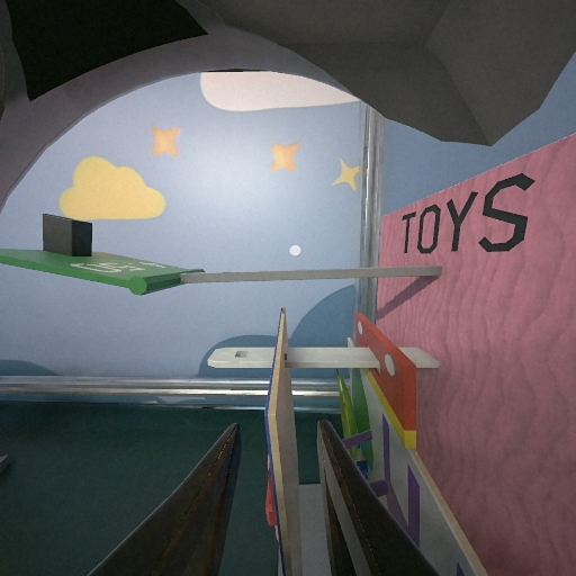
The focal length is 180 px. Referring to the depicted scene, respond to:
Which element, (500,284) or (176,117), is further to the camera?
(176,117)

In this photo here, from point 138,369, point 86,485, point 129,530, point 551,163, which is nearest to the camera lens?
point 551,163

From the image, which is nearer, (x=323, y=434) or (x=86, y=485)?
(x=323, y=434)

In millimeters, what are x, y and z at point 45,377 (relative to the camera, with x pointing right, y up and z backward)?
(-626, -231, -460)

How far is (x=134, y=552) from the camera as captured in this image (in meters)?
0.035

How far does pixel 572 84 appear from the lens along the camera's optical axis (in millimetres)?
112

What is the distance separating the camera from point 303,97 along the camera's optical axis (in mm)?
356

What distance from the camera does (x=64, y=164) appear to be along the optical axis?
0.402m

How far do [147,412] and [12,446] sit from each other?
0.242 m

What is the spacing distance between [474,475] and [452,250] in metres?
0.125

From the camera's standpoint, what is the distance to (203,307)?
448mm

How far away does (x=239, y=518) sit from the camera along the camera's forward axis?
10.42 inches

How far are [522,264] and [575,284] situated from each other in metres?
0.016

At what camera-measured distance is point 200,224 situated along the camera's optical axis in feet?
1.371

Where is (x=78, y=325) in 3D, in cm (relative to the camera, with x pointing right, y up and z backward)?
(-55.4, -9.9, -47.0)

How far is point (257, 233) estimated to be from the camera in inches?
16.45

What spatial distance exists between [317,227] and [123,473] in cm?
60.8
